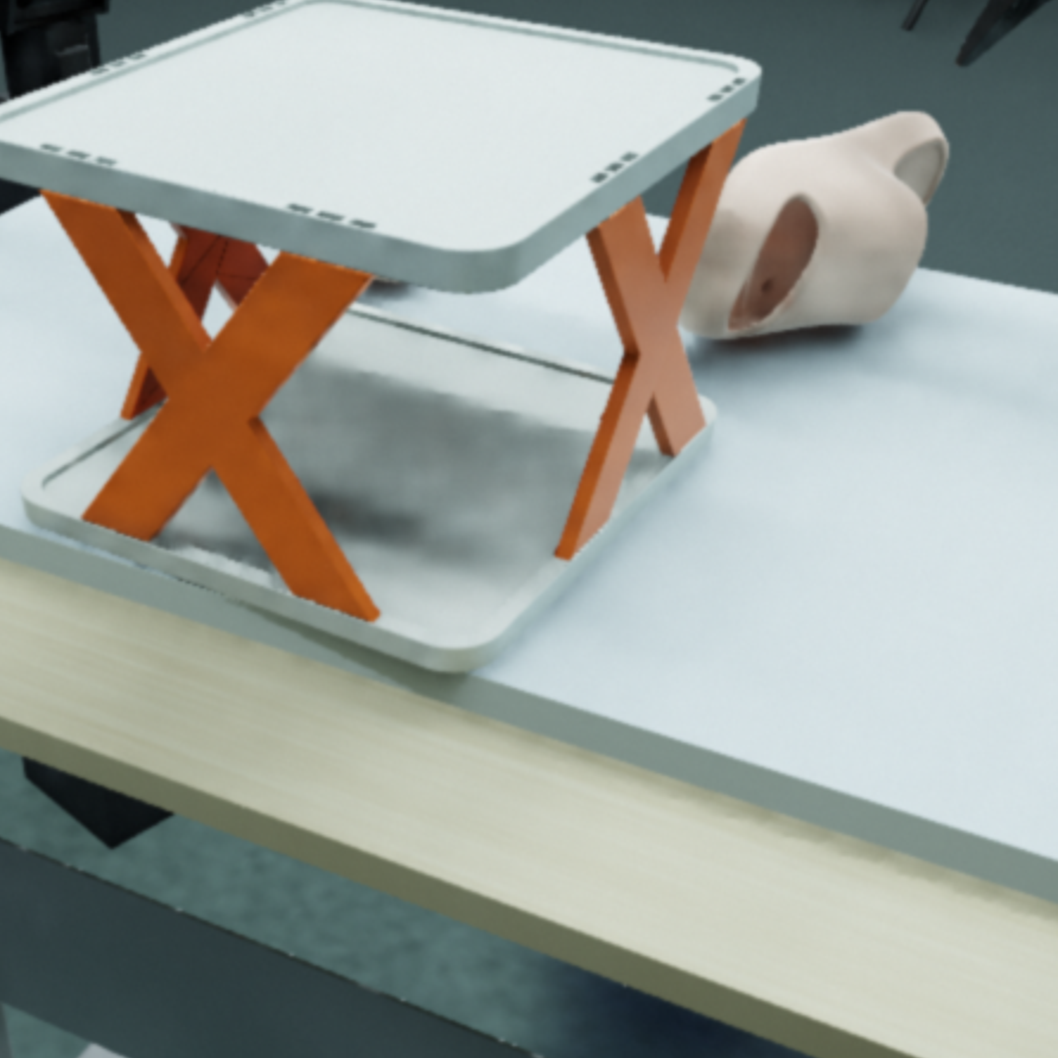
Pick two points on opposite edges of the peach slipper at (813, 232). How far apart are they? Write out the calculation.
Actual size ≈ 9.8 cm
Endpoints: (803, 140), (823, 324)
Size in the image = √((823 − 803)² + (324 − 140)²) = 185 px
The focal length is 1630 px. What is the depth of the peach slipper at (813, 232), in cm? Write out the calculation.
Distance from the camera = focal length × actual size / size in the image = 1630 × 9.8 / 185 = 86.3 cm
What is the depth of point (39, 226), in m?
1.02
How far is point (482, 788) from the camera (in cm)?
61.8
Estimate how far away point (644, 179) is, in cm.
62.3
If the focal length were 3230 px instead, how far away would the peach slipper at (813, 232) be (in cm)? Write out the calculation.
Distance from the camera = focal length × actual size / size in the image = 3230 × 9.8 / 185 = 171.1 cm
